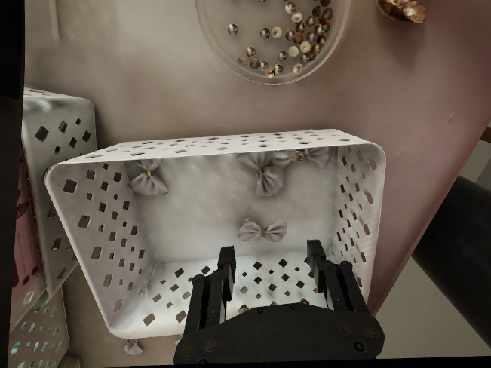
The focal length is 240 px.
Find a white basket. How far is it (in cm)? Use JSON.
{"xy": [205, 214], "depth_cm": 20.9}
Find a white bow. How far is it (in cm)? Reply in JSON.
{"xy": [137, 185], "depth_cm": 18.9}
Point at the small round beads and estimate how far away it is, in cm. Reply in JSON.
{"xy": [312, 36], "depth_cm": 16.2}
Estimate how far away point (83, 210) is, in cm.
14.6
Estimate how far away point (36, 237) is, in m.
0.139
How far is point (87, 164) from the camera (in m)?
0.151
